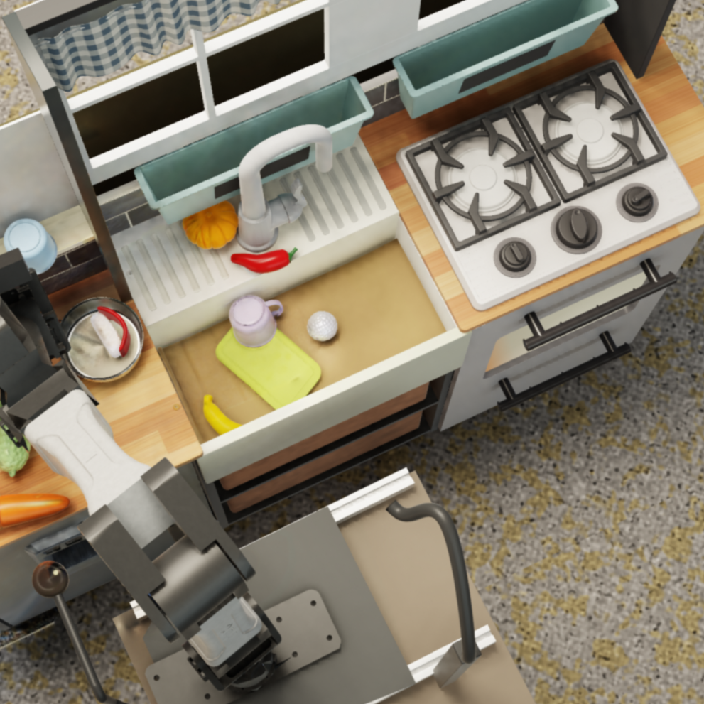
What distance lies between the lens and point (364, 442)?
7.046 ft

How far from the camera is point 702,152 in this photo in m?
1.808

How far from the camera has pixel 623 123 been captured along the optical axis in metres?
1.804

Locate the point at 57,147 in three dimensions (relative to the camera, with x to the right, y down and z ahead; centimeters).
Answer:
(-28.4, -19.7, 148.6)

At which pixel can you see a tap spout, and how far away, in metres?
(251, 181), 1.600 metres

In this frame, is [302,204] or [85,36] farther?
[302,204]

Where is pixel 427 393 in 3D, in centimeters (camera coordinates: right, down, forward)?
(10.2, 5.6, 207.9)

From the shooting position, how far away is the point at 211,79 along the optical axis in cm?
175.0

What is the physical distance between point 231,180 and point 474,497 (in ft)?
2.475

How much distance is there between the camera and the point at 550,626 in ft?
7.137

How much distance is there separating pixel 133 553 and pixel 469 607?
0.939 ft

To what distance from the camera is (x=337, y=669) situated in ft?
5.309

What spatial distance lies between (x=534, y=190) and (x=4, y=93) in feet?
3.270

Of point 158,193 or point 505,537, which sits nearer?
point 158,193

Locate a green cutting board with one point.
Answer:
(278,363)

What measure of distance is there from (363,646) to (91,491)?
468 mm

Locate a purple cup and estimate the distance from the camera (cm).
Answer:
[246, 325], 177.9 cm

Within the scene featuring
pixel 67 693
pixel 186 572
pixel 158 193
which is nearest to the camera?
pixel 186 572

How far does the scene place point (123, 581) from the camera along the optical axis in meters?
1.225

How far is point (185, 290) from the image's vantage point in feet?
5.744
